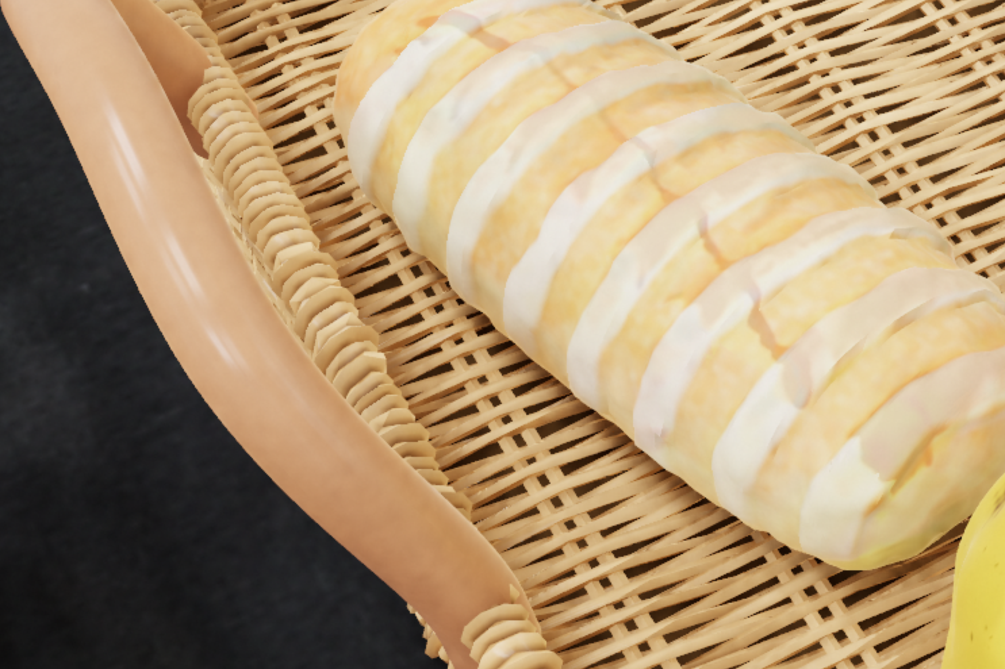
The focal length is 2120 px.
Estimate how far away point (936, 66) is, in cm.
40.0
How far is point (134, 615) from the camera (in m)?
0.348
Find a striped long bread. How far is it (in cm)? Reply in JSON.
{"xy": [728, 241], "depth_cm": 32.0}
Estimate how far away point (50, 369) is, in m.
0.382
